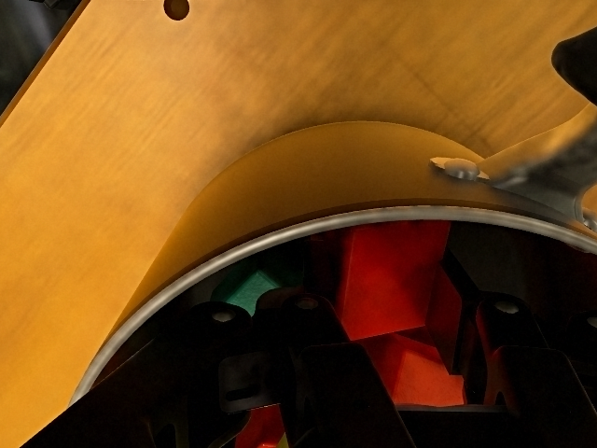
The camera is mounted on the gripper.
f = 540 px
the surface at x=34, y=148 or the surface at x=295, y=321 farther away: The surface at x=34, y=148.
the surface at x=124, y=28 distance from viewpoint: 18.3 cm.
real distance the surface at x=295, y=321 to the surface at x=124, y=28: 12.7 cm.
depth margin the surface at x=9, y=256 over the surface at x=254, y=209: 9.4 cm.
